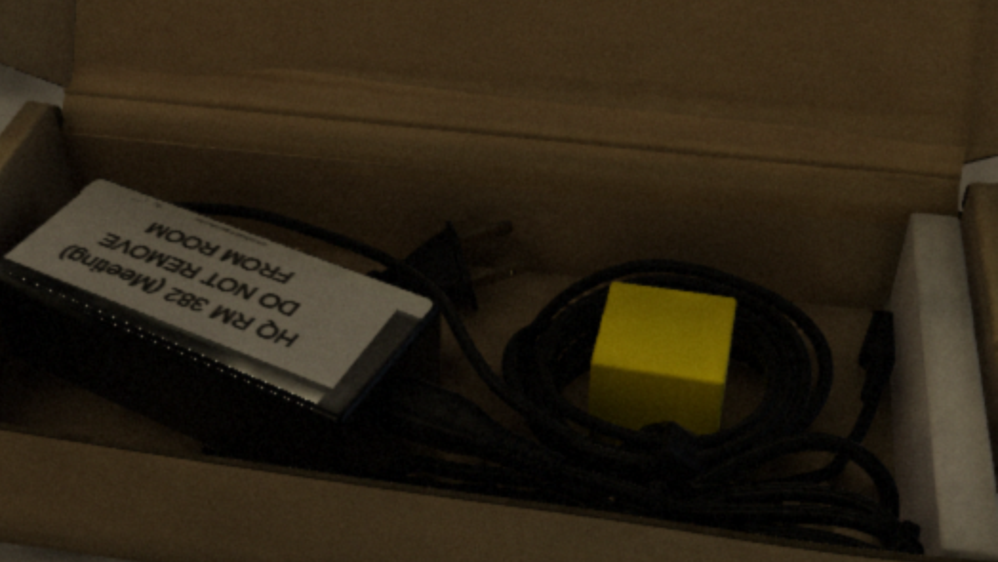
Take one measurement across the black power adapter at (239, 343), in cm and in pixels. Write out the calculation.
Physical span ≈ 14.9 cm
Opposite edges: (2, 255), (562, 464)
Span in the image = √((562 - 2)² + (464 - 255)²) = 598 px
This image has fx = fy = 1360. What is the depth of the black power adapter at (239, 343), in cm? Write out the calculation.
Depth = focal length · physical span / span in the image = 1360 · 14.9 / 598 = 33.9 cm
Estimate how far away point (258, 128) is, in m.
0.378
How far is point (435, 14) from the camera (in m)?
0.364
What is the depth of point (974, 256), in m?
0.320
